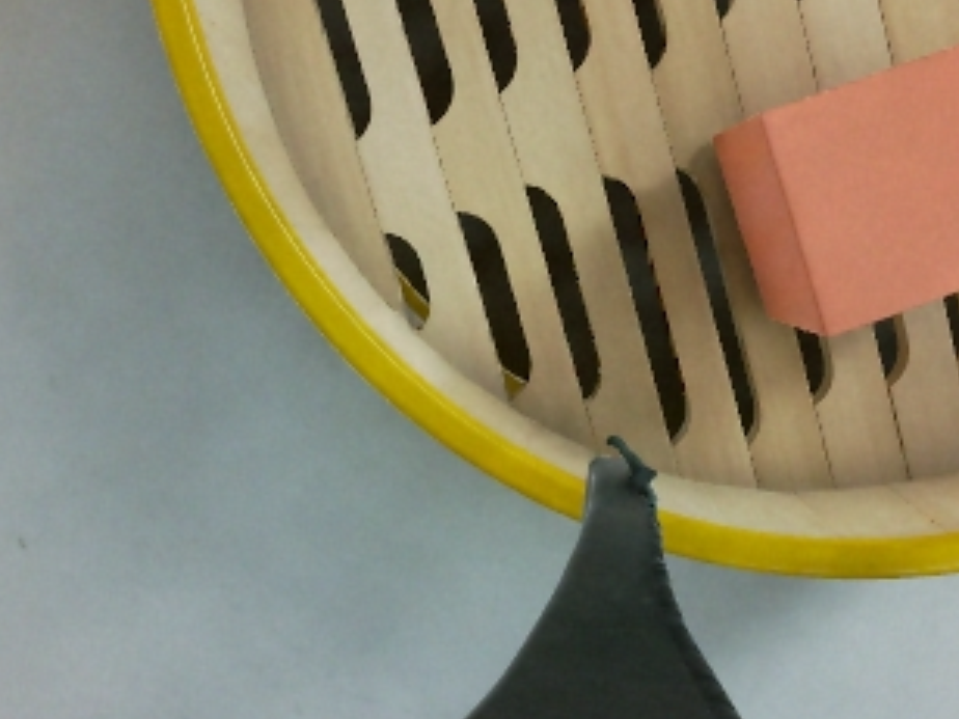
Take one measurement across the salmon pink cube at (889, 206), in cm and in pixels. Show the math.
True size ≈ 3.4 cm
Endpoints: (849, 84), (922, 304)
Size in pixels = √((922 − 849)² + (304 − 84)²) = 232 px
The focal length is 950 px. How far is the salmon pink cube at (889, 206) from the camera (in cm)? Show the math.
Distance from the camera = focal length × true size ÷ size in pixels = 950 × 3.4 ÷ 232 = 13.9 cm
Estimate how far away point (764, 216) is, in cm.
15.3
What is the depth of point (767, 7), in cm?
16.8
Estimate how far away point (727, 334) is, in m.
0.203
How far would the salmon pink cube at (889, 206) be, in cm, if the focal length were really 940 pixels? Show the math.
Distance from the camera = focal length × true size ÷ size in pixels = 940 × 3.4 ÷ 232 = 13.8 cm
